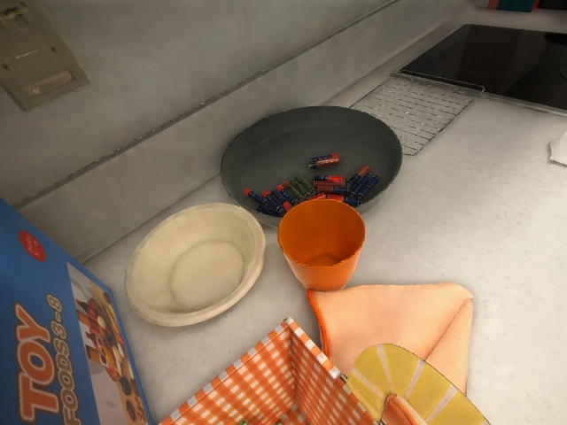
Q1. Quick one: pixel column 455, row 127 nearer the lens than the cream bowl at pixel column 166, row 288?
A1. nope

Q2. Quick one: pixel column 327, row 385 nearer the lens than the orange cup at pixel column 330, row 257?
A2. yep

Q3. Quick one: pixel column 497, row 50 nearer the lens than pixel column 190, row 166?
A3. nope

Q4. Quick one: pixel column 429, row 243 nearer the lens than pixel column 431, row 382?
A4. nope

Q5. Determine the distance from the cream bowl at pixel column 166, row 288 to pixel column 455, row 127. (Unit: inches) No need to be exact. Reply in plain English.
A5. Looks like 19 inches.

